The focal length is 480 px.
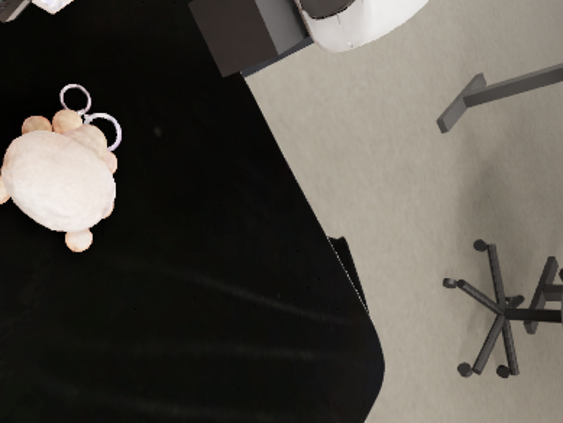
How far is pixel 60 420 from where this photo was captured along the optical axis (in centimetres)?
29.3

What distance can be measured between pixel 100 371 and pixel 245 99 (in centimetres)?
26.0

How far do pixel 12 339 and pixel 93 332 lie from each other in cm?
5.1

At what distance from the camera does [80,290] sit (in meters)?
0.311

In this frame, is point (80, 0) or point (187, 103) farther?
point (187, 103)

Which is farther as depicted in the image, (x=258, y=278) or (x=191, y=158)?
(x=258, y=278)

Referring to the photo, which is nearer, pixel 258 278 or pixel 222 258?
pixel 222 258

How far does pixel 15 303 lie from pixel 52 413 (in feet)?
0.240

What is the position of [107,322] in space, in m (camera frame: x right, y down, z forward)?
(-0.122, 0.076, 0.322)

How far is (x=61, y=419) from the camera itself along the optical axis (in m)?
0.294

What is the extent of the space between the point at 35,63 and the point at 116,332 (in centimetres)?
19.3

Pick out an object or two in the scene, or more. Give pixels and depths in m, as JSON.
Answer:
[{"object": "plush keychain", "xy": [55, 167], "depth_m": 0.259}]

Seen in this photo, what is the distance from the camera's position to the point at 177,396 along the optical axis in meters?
0.354

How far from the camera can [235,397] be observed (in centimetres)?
39.2

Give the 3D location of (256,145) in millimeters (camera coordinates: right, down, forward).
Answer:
(-26, -61, 441)

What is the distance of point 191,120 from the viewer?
15.42 inches

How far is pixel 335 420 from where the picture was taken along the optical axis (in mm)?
472

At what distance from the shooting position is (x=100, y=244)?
32.4cm
